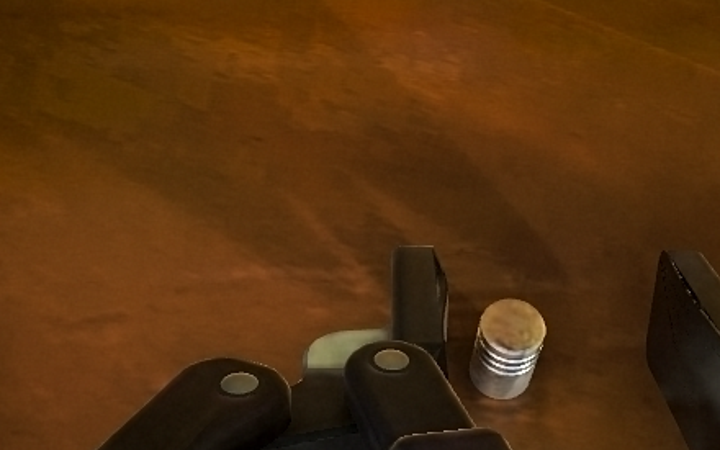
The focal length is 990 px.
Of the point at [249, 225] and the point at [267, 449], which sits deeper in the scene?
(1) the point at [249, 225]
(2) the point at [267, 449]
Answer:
(1) the point at [249, 225]
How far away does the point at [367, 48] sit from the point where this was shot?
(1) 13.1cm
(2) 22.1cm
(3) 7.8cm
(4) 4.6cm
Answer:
(2) 22.1cm
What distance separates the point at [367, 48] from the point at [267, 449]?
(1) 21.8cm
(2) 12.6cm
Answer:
(2) 12.6cm
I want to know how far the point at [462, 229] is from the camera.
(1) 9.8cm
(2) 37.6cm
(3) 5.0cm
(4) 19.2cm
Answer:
(4) 19.2cm
